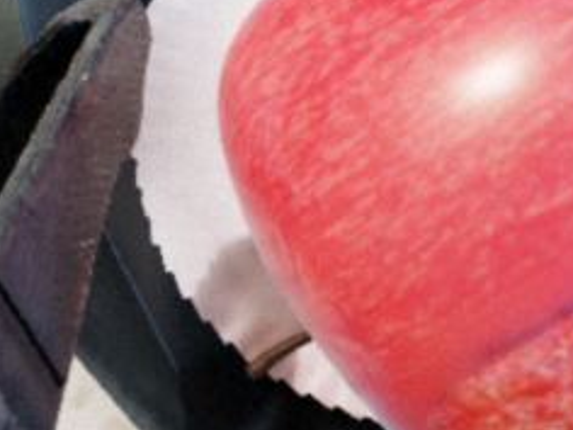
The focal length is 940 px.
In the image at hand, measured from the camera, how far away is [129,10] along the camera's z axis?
119mm

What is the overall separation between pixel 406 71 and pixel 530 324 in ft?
0.081

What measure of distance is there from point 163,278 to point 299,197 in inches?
2.63

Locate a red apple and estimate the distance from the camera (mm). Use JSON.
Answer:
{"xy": [511, 98], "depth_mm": 79}

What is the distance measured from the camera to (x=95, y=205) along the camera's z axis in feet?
0.363

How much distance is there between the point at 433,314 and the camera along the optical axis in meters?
0.082

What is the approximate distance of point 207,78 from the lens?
0.537ft

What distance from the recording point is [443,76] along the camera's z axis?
82 mm

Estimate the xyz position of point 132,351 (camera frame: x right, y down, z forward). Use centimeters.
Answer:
(-2.2, 2.0, 14.7)

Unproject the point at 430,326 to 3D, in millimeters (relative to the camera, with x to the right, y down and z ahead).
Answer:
(13, 10, 82)

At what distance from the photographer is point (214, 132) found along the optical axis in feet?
0.538

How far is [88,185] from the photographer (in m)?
0.108

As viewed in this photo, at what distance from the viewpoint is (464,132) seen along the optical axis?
8.0 cm
